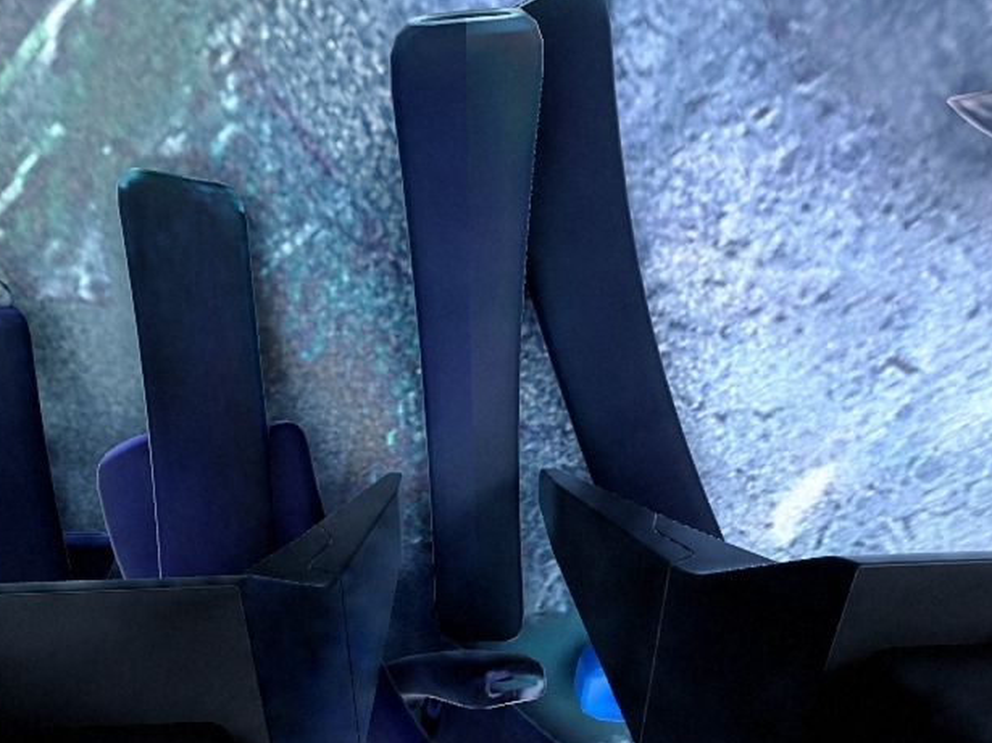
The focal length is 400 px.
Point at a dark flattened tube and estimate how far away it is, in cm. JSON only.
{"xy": [471, 411], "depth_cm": 10.3}
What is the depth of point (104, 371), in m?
0.11
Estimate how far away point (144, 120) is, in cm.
9.5
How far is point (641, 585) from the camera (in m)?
0.06
